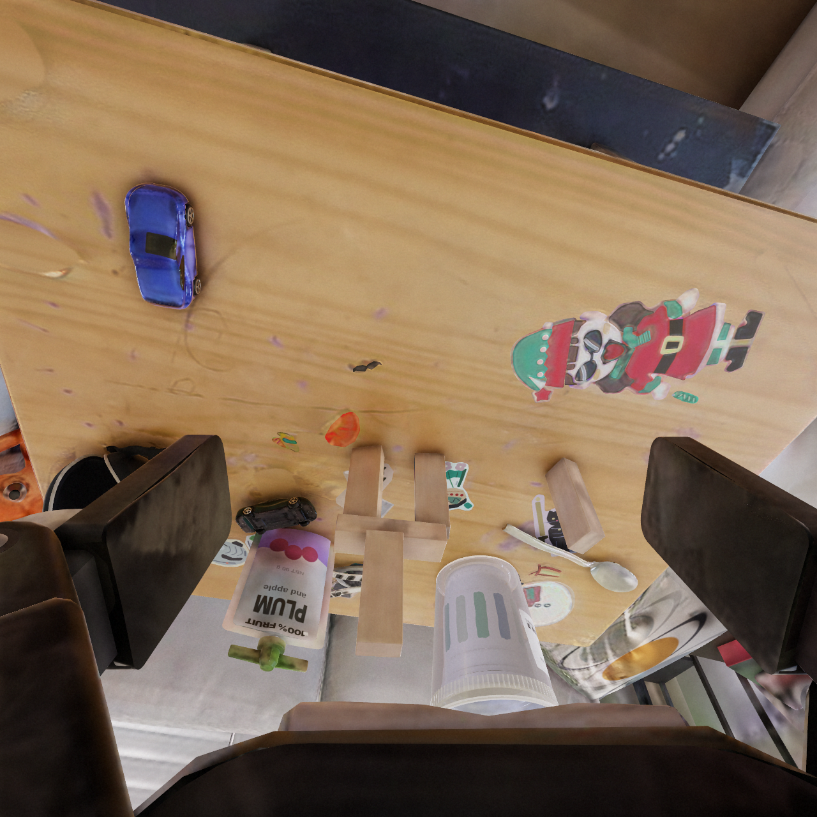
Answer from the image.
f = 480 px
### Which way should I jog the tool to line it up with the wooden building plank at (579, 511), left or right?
right

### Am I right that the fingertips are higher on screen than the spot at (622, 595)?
yes

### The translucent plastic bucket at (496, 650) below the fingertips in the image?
yes

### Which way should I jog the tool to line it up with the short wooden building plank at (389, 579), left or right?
left

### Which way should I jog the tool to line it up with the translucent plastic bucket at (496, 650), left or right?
right

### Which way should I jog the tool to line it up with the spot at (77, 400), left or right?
left

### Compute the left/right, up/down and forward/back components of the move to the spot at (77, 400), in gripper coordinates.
left by 25.7 cm, down by 5.2 cm, forward by 24.9 cm

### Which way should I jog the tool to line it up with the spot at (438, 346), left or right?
right

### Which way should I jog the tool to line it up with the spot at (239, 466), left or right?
left

